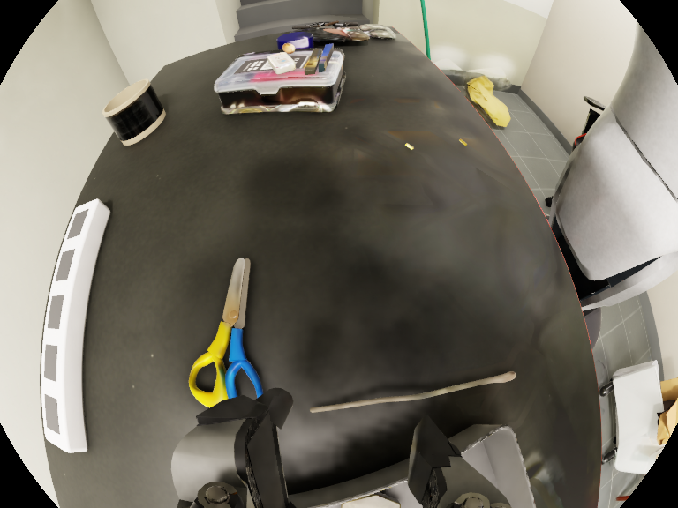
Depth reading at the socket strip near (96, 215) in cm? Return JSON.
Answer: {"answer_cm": 20.7}
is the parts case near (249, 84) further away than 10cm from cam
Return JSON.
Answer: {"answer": true}
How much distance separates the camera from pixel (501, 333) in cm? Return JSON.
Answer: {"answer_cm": 17.0}
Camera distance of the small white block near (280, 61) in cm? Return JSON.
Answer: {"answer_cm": 25.0}
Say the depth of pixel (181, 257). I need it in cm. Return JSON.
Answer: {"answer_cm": 20.5}
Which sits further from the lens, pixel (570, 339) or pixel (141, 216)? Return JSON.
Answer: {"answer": "pixel (141, 216)"}
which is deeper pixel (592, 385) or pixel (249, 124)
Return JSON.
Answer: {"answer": "pixel (249, 124)"}
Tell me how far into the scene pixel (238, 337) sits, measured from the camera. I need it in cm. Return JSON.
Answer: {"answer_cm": 16.8}
